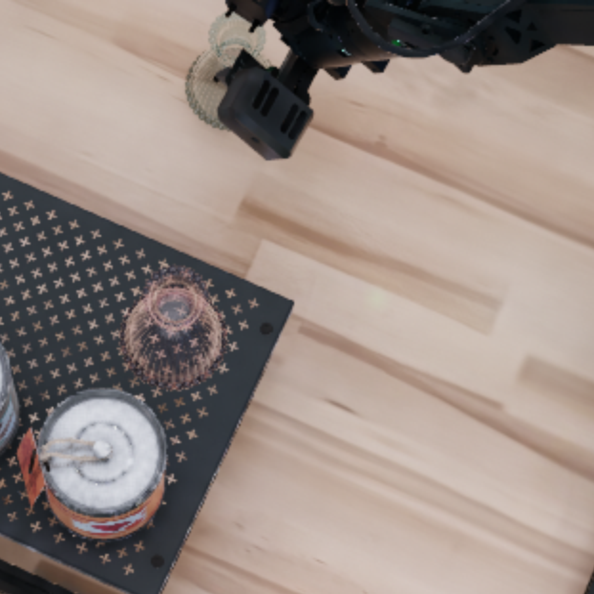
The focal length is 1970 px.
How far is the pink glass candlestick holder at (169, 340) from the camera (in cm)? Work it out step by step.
Actual span ≈ 6.9 cm
Opposite edges: (122, 355), (217, 307)
Apparent span = √((217 - 122)² + (355 - 307)²) = 106 px
Depth = focal length · actual span / apparent span = 1970 · 6.9 / 106 = 128.2 cm
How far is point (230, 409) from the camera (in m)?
1.256
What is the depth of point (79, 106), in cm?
145.2
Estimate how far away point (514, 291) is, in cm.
141.8
